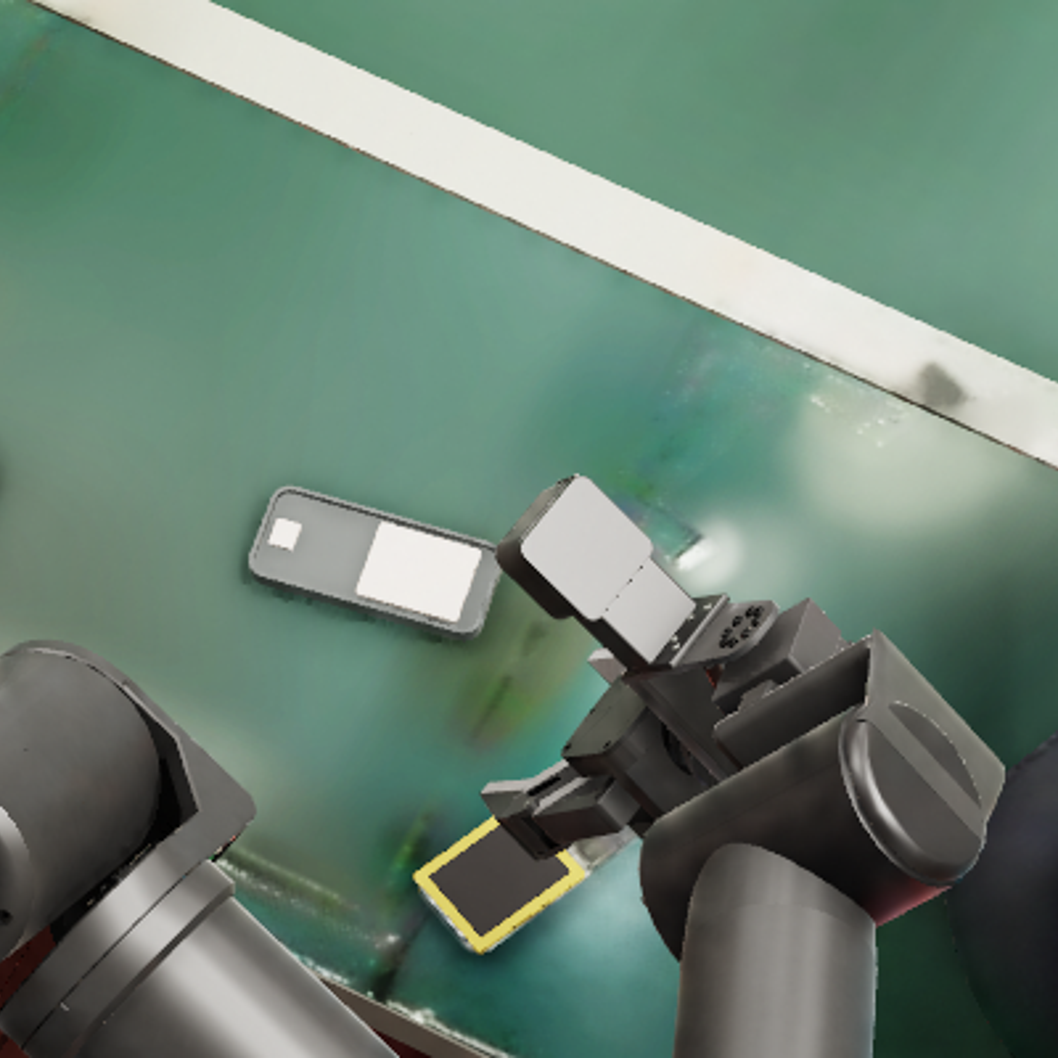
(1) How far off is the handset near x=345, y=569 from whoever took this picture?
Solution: 2.69 metres
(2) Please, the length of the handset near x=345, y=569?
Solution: 0.11 metres
